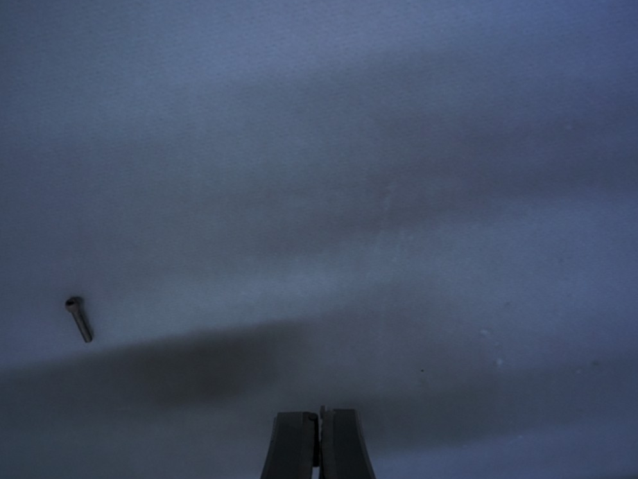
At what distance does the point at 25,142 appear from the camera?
0.120 m

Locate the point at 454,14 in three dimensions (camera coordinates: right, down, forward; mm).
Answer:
(23, -38, 104)

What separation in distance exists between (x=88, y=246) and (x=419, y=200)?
0.235ft

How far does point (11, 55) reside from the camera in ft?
0.359

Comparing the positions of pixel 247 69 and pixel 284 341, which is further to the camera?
pixel 284 341

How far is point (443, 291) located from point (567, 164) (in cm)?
3.9

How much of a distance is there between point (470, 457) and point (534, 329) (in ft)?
0.169

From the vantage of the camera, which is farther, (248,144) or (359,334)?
(359,334)

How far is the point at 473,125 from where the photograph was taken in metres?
0.116

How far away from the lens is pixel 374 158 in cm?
12.1

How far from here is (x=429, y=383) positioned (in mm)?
159

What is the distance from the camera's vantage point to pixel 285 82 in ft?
0.367

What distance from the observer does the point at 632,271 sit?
137 millimetres

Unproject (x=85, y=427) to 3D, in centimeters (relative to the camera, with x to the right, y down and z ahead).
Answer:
(-6.5, 5.2, 17.2)

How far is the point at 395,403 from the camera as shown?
0.538 feet

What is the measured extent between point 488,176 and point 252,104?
0.048 m

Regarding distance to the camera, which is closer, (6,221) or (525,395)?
(6,221)
